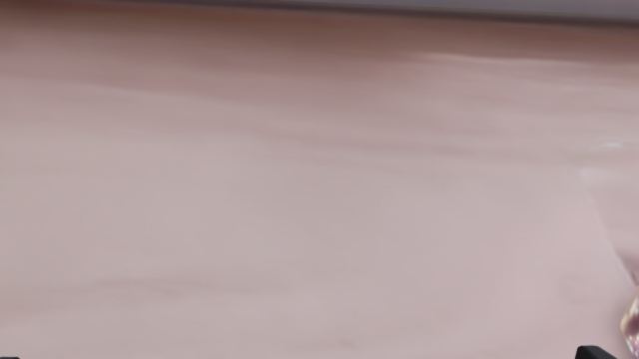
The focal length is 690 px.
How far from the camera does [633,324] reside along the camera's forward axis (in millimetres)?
285

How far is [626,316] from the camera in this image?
0.291 meters

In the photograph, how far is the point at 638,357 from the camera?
286mm

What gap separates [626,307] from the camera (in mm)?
301

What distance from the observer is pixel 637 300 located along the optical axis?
0.281 meters

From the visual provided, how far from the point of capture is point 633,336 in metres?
0.286

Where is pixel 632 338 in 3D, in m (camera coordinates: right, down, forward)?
(0.131, 0.067, 0.287)

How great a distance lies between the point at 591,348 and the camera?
0.106 metres

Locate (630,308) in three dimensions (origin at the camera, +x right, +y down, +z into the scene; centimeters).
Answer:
(13.0, 5.4, 28.8)

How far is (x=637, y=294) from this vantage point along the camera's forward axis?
283 mm

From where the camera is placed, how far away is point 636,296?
11.16 inches

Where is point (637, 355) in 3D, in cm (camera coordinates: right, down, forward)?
(13.2, 7.3, 28.6)
